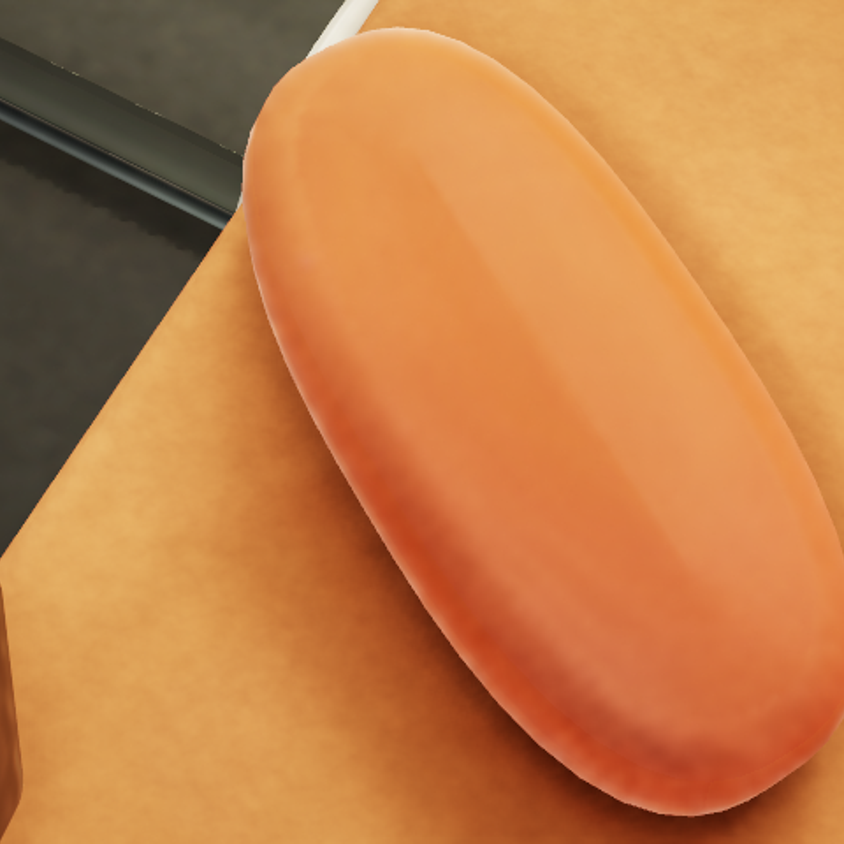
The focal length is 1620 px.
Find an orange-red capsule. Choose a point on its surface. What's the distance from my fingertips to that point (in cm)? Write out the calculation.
Where the fingertips would meet: pixel (487, 632), depth ~ 14.7 cm
Orange-red capsule: pixel (656, 586), depth ~ 14.5 cm
Forward = object depth - fingertip depth = 14.5 - 14.7 = -0.2 cm
Right of the fingertips ~ 1.5 cm
Down from the fingertips ~ -0.4 cm
Straight-line distance = sqrt(forward**2 + right**2 + down**2) = sqrt((-0.2)**2 + 1.5**2 + (-0.4)**2) = 1.6 cm
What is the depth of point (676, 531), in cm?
14.6
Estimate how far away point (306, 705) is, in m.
0.160
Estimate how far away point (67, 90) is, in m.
0.792
